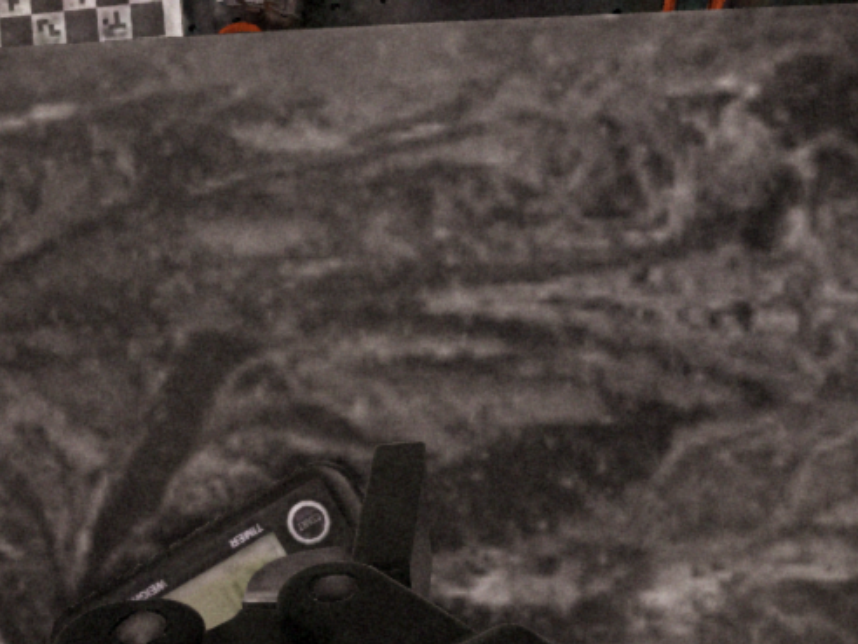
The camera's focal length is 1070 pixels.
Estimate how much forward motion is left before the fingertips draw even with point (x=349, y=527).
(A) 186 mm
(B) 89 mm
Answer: A
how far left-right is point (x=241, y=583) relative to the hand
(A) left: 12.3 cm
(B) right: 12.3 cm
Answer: A
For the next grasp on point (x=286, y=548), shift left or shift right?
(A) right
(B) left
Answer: B
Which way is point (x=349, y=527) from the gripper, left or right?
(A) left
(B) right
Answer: A
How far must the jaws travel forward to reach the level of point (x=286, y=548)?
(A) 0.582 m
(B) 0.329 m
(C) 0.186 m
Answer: C
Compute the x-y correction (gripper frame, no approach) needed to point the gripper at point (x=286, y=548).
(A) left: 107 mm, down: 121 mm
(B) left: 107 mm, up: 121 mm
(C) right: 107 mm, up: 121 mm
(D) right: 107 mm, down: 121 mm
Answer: A
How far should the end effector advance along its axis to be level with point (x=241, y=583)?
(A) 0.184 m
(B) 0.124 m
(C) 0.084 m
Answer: A
